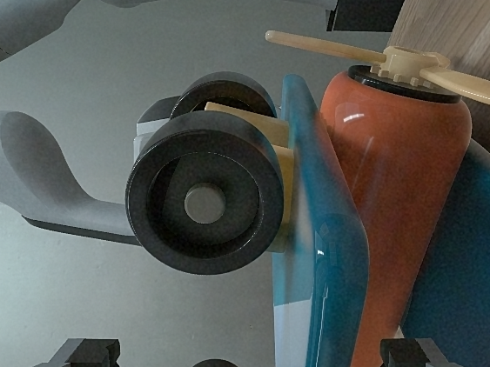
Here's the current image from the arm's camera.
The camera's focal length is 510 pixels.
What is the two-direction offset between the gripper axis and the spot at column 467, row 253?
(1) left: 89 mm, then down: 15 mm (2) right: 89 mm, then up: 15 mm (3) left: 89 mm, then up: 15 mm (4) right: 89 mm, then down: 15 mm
2
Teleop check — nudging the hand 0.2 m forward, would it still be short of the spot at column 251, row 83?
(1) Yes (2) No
2
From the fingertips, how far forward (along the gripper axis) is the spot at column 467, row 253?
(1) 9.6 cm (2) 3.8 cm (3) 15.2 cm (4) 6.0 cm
4
